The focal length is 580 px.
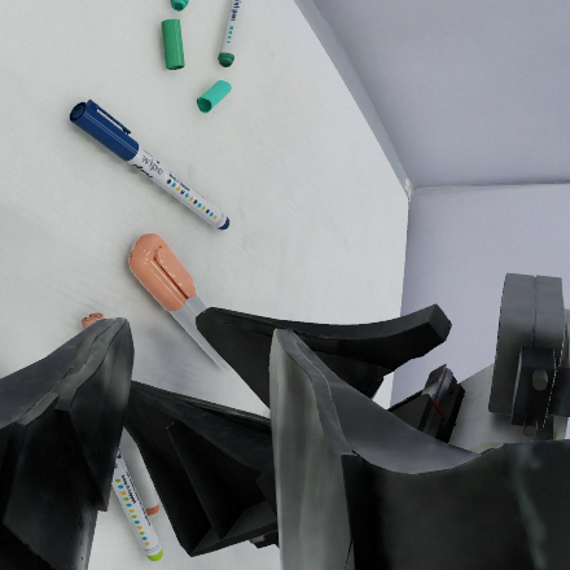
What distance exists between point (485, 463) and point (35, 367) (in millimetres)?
86

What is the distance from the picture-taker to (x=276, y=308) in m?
0.466

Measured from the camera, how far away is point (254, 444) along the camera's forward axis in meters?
0.197

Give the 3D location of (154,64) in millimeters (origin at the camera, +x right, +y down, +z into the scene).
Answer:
(-76, -134, 325)

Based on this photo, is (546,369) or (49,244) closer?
(546,369)

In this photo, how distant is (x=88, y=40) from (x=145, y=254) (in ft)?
0.393

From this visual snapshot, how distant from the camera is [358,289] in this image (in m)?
0.647

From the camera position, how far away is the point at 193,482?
212 mm

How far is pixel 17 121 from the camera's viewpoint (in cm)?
23.5

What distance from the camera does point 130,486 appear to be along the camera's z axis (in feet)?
0.947

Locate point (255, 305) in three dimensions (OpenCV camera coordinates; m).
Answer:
(-0.022, 0.015, 0.435)

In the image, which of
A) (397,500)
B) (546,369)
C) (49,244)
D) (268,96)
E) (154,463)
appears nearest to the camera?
(397,500)

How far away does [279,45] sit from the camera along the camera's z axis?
47.8 cm

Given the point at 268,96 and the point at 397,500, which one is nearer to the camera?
the point at 397,500

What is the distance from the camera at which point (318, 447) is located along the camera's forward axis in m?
0.088

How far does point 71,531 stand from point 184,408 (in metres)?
0.125

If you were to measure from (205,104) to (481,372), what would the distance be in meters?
0.248
